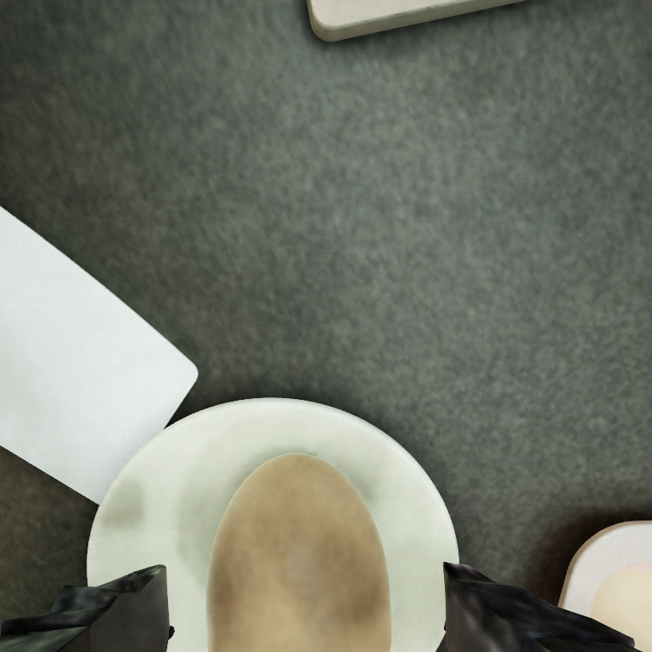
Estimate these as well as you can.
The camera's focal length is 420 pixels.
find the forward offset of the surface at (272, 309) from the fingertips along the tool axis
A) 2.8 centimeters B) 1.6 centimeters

B

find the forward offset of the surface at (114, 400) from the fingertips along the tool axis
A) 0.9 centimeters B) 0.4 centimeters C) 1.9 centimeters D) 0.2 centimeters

C

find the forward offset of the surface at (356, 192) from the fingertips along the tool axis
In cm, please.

0.9 centimeters.

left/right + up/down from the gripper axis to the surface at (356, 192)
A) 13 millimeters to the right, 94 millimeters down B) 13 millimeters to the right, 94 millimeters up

B

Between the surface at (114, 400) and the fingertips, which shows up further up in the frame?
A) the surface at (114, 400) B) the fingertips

A

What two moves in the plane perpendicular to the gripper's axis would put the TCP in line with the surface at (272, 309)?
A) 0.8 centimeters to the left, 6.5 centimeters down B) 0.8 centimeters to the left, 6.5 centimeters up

B

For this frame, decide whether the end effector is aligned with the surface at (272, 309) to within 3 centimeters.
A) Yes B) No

B

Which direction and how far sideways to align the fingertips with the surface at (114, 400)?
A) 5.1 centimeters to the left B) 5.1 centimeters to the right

A

